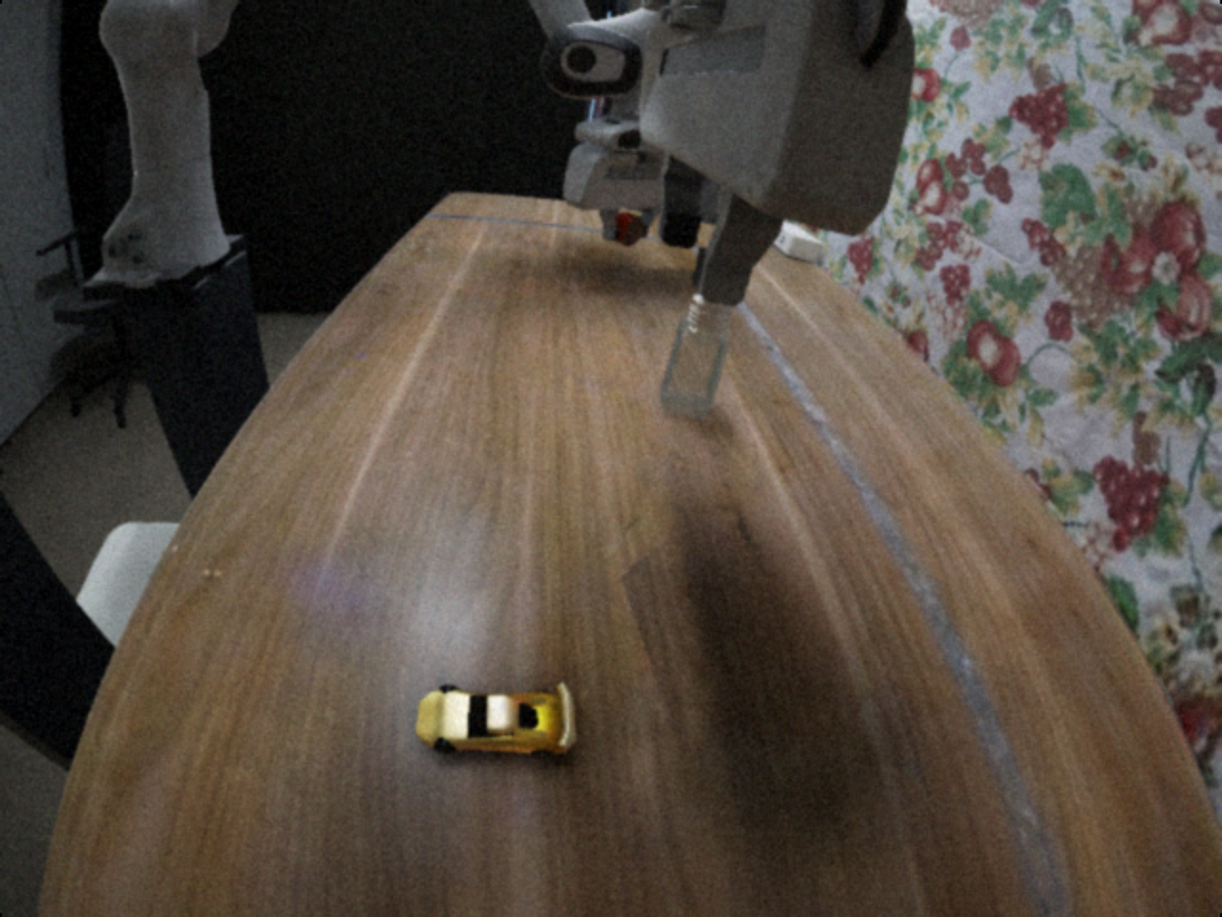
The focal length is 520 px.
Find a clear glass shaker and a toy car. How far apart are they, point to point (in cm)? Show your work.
Clear glass shaker: at (694, 354), depth ≈ 37.8 cm
Toy car: at (472, 713), depth ≈ 19.3 cm
Offset in the image plane ≈ 21.6 cm
Depth offset = 37.8 - 19.3 = 18.5 cm
Straight-line distance = √(offset in the image plane² + depth offset²) = √(21.6² + 18.5²) = 28.4 cm
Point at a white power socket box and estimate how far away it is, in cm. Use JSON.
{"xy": [806, 247], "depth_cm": 90.7}
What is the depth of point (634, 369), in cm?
45.8
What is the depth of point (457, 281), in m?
0.558
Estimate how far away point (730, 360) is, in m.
0.509
